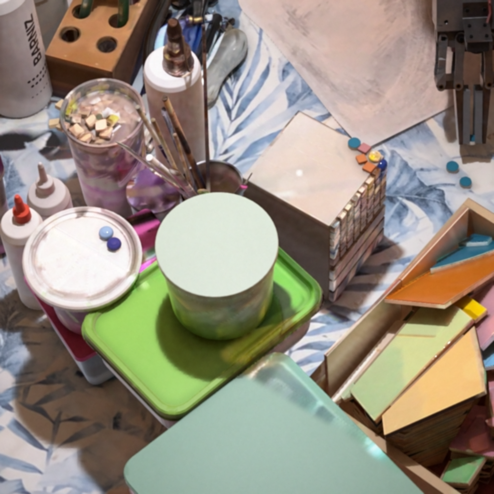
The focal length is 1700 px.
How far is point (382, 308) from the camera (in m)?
1.673
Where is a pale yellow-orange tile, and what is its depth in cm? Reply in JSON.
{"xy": [444, 388], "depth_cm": 157.5}
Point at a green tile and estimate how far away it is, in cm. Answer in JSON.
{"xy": [459, 466], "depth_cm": 159.9}
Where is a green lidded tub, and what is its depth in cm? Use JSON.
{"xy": [222, 281], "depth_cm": 149.3}
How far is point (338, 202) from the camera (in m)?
1.679
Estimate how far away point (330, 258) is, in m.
1.720
